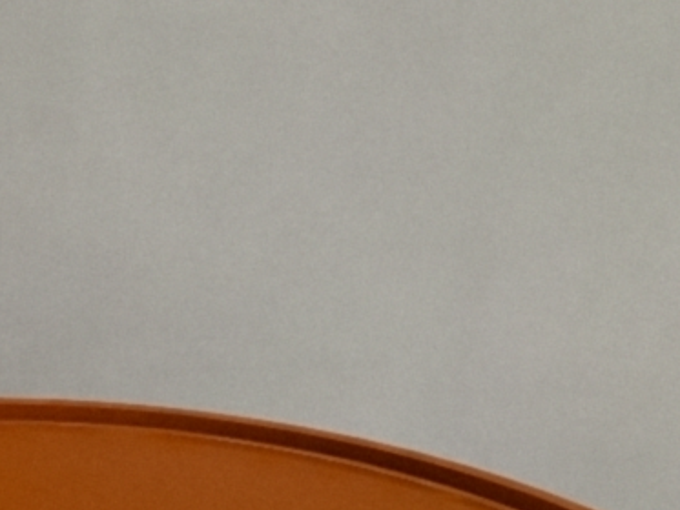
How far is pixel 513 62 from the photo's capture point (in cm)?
85.6

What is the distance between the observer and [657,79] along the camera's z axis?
889mm

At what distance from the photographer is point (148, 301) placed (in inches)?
31.97

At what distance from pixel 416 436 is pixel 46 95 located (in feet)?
0.871

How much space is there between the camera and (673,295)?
0.921 metres

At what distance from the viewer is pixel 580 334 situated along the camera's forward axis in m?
0.905

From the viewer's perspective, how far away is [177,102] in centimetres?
79.6

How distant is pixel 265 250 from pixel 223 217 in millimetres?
28

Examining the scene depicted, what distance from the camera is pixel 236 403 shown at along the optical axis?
84.1cm

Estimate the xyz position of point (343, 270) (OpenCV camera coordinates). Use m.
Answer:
(0.001, 0.008, 0.847)

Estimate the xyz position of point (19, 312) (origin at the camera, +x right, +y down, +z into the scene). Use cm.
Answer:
(-15.1, 2.7, 78.9)

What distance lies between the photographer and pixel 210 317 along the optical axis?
2.710ft

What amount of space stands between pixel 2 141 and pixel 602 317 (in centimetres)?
33.4

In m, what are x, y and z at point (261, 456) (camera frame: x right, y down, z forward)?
(-0.005, 0.013, 0.108)

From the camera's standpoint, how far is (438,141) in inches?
33.49
